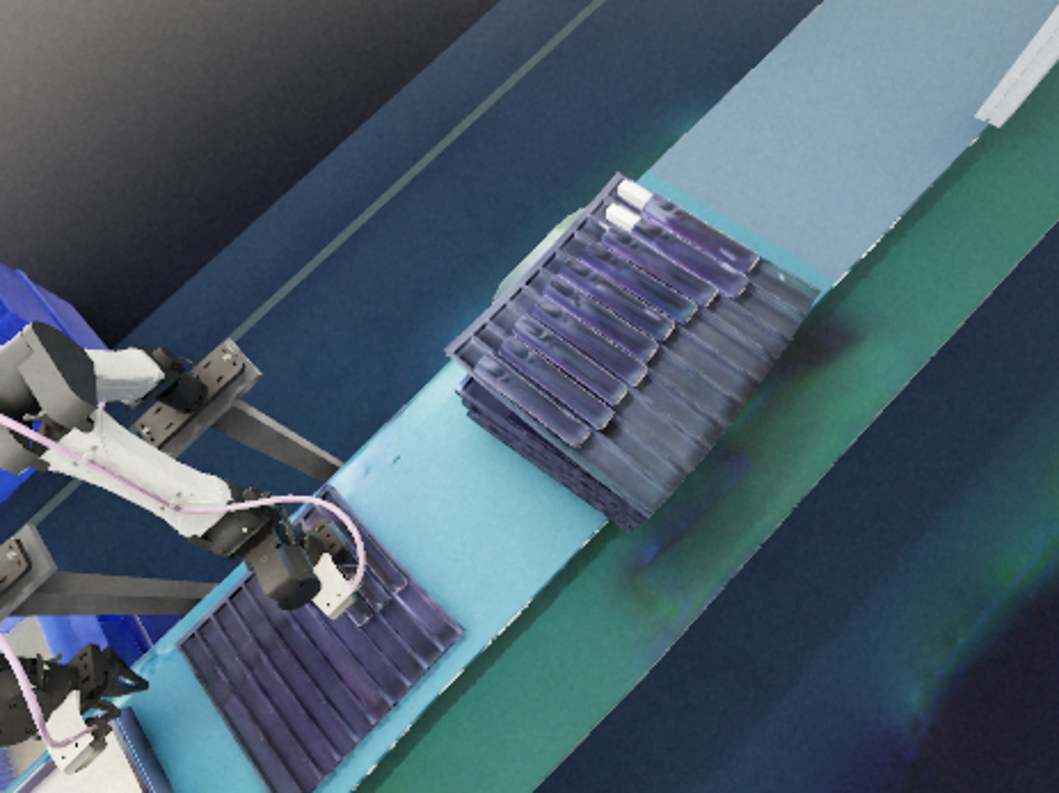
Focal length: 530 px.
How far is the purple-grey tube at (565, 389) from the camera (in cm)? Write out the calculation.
Actual size: about 17.9 cm
Edge pixels: (503, 342), (607, 421)
Apparent size = sqrt((607 - 503)^2 + (421 - 342)^2) = 131 px
Distance = focal length * actual size / apparent size = 530 * 17.9 / 131 = 72.4 cm
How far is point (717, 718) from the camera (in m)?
1.437
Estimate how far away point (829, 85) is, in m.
1.043
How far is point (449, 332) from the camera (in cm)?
198.9
